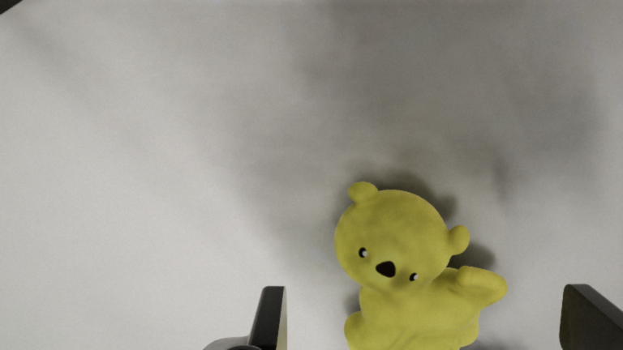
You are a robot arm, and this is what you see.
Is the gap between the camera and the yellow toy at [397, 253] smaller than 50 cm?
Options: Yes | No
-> Yes
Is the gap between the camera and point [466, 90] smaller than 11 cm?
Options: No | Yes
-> No
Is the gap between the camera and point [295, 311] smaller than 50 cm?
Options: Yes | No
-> Yes
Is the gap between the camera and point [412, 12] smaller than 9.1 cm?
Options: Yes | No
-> No
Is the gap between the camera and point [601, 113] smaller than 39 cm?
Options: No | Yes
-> Yes
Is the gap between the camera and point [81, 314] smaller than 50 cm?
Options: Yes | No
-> Yes
